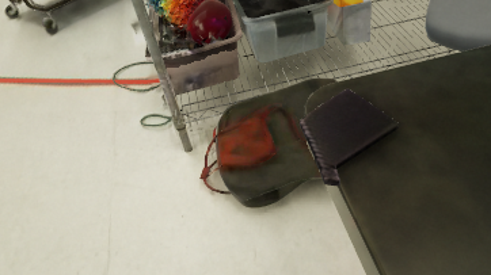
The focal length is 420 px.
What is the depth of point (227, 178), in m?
1.008
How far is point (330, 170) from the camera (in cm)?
13.1
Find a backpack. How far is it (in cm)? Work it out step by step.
Position in the image: (262, 130)
Opposite edges: (255, 208), (273, 90)
Size in the image = sqrt((273 - 255)**2 + (208 - 90)**2) = 119 px
Actual size ~ 31.8 cm
Depth = focal length * actual size / size in the image = 420 * 31.8 / 119 = 112.2 cm
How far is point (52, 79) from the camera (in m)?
1.579
